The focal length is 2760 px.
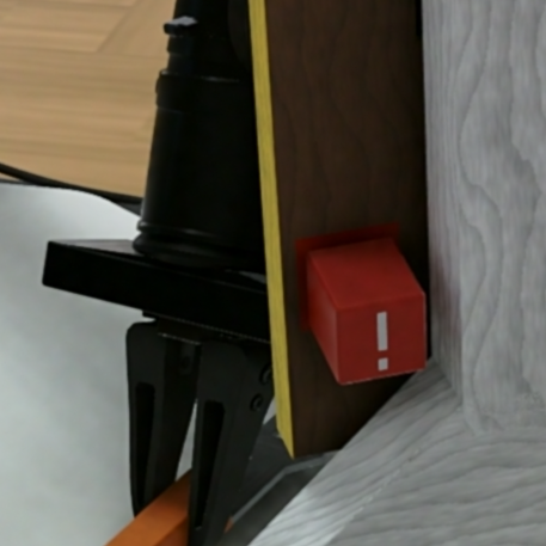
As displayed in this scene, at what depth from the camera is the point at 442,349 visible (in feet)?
2.208

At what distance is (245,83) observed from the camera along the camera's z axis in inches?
34.07

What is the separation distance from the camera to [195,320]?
0.877 m

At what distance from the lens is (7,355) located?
1.044 metres

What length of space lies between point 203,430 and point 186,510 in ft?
0.093

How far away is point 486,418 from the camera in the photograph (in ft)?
2.189

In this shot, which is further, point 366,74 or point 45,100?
point 45,100

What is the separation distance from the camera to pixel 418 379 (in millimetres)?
682

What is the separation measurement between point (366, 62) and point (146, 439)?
0.292 meters

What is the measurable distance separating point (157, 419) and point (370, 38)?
28.4 centimetres

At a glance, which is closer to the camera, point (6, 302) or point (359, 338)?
point (359, 338)

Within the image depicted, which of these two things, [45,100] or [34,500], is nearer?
[34,500]

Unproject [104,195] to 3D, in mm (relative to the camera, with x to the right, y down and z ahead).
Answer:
(-80, -37, 1302)

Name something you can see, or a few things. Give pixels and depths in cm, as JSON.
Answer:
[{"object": "red block", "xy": [348, 314], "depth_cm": 64.4}, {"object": "wrench", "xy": [151, 543], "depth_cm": 88.6}]

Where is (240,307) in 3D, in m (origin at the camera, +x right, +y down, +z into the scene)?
(-0.010, 0.011, 0.868)

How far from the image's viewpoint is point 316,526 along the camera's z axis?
68.0cm

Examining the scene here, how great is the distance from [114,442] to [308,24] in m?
0.374

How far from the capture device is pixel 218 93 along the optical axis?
86.7cm
